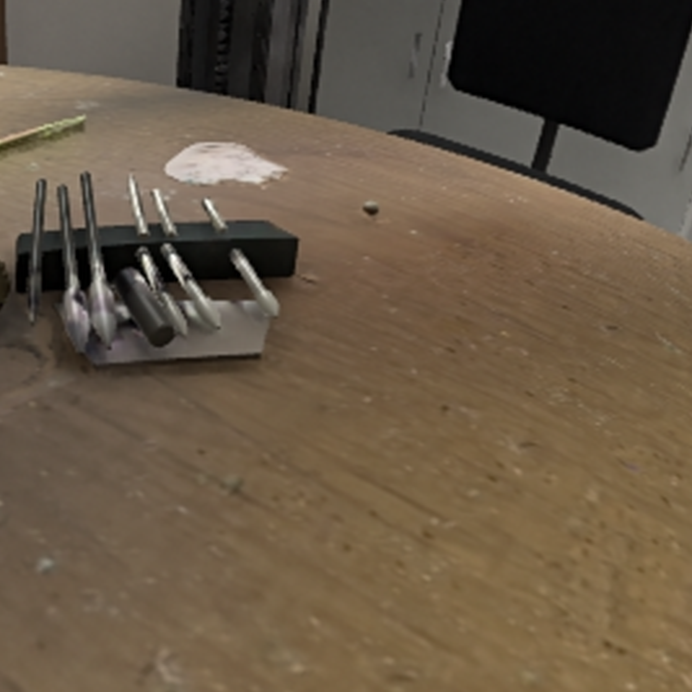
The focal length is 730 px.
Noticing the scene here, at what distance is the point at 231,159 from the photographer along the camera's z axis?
0.831 feet

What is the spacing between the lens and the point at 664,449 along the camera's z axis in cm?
14.6

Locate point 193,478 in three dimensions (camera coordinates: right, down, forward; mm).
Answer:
(-26, 22, 120)

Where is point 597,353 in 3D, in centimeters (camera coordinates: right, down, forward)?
(6.2, 0.0, 17.6)

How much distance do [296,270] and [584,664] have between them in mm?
123

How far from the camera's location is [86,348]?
0.144m

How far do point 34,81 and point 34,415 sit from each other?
30.4 cm

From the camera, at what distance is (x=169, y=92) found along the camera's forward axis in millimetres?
346

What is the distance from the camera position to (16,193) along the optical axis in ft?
0.727

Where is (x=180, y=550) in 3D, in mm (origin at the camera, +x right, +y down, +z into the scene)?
(-26, 31, 106)

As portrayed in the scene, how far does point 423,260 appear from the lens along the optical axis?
20.5 centimetres

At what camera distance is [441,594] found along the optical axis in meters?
0.105

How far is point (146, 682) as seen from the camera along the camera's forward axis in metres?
0.086

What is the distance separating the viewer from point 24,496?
0.366 feet
